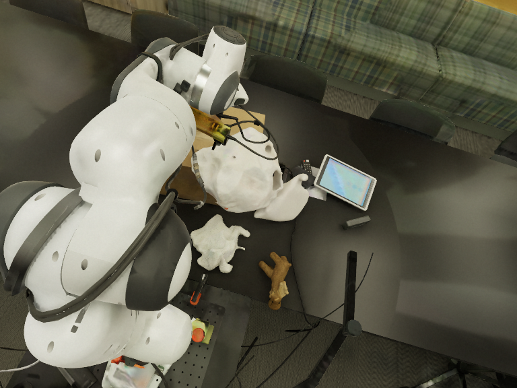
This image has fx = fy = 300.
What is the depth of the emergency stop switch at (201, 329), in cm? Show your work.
Real size: about 6.5 cm
Endpoints: (197, 342), (204, 320)
Size in the image = sqrt((204 - 197)^2 + (342 - 320)^2) = 23 px
Distance from the camera = focal length * real size / size in the image = 300 * 6.5 / 23 = 84.8 cm
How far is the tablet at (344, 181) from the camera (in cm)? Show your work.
Real size: about 28.7 cm
Endpoints: (319, 169), (371, 195)
Size in the image = sqrt((371 - 319)^2 + (195 - 169)^2) = 58 px
Distance from the camera = focal length * real size / size in the image = 300 * 28.7 / 58 = 148.4 cm
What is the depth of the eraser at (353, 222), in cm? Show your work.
Real size: about 13.8 cm
Endpoints: (342, 226), (370, 218)
Size in the image = sqrt((370 - 342)^2 + (226 - 218)^2) = 29 px
Distance from the camera = focal length * real size / size in the image = 300 * 13.8 / 29 = 142.8 cm
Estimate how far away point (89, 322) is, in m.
0.329
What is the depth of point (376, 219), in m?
1.480
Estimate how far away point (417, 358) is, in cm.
189.8
